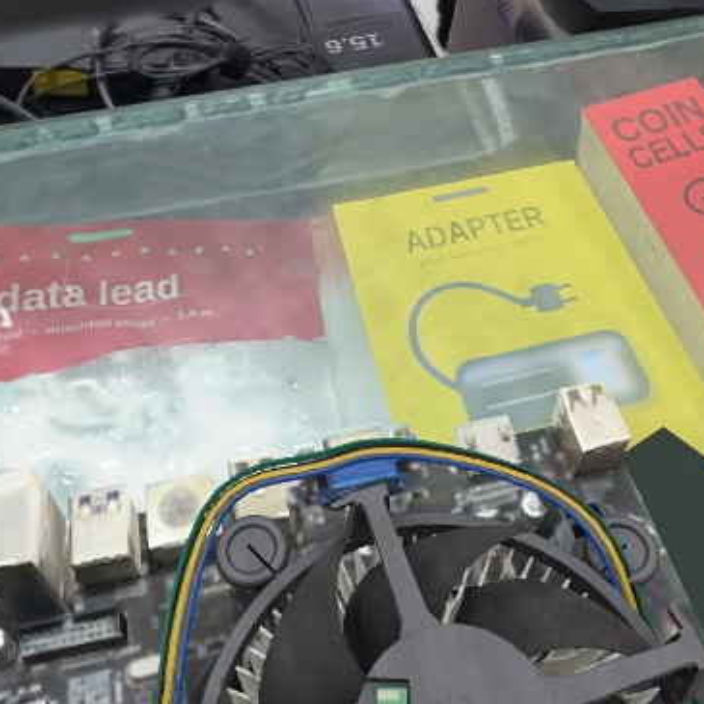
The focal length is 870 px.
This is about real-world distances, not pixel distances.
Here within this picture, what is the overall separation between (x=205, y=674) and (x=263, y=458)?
0.05 metres

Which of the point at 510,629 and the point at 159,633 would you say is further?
the point at 159,633

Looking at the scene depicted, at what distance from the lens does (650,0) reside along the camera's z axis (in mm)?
389

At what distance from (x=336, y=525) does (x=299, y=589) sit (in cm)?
5.3

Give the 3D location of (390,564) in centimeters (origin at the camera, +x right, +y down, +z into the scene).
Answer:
(0.7, 3.7, 15.9)

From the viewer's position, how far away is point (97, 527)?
0.664ft

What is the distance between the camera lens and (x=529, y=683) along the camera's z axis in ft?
0.48

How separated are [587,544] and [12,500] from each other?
0.12 meters

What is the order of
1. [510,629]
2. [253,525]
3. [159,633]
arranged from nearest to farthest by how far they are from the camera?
[510,629]
[253,525]
[159,633]

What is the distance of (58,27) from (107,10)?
32 millimetres

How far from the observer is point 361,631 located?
0.556 ft

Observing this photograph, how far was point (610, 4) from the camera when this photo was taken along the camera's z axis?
0.39m

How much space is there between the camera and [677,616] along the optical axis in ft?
0.50

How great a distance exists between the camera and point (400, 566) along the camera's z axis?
159mm

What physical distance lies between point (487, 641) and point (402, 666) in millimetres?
15

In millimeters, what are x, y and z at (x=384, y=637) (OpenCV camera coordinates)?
(6, 52, 166)

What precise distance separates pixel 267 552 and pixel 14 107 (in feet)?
1.24

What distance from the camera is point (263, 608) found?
17.4cm

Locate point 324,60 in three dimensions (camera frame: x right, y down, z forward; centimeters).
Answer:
(-1.6, -17.1, 49.5)

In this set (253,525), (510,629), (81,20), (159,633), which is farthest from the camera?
(81,20)

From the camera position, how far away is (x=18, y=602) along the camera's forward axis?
0.19 meters
